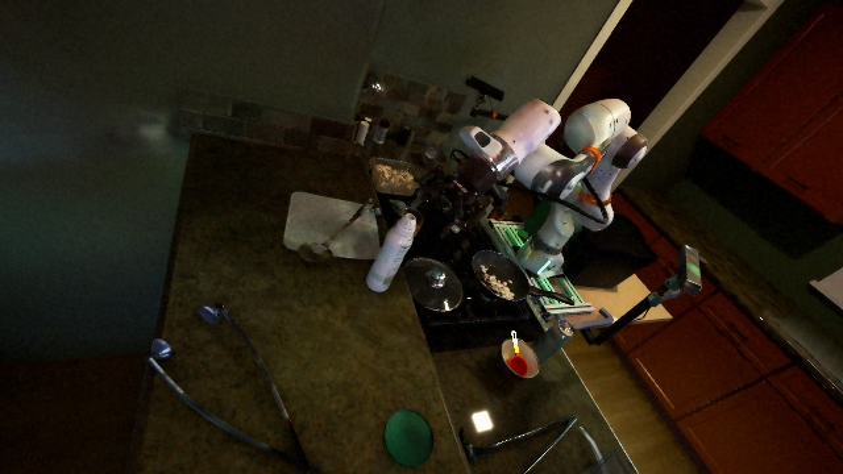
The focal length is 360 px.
the green lid at pixel 408,443 grip opening (metres) = 0.086
the glass lid at pixel 424,278 depth from viewpoint (metres) = 0.984
farther from lens, the dark storage bin at pixel 605,240 or the white spray bottle at pixel 398,242 = dark storage bin
more remote of the green lid at pixel 408,443 and the bowl at pixel 530,361 = bowl
the serving spoon at pixel 315,257 distance from lens (metres) = 0.765
